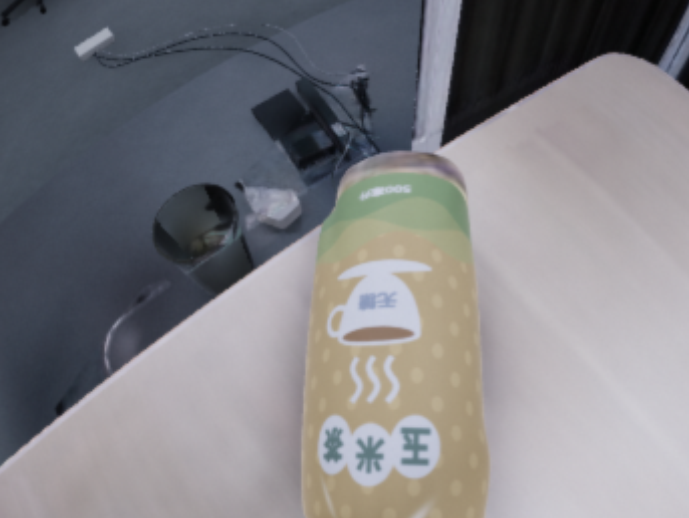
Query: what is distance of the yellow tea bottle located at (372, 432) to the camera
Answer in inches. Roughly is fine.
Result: Roughly 5 in.
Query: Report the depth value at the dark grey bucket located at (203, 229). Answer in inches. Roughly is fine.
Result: Roughly 38 in.
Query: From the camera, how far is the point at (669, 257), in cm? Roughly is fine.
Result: Roughly 21 cm.
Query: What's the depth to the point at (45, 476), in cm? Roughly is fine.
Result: Roughly 19 cm.
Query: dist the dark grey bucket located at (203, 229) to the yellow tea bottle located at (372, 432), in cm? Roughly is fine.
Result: Roughly 90 cm.
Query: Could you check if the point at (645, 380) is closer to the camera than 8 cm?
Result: No.
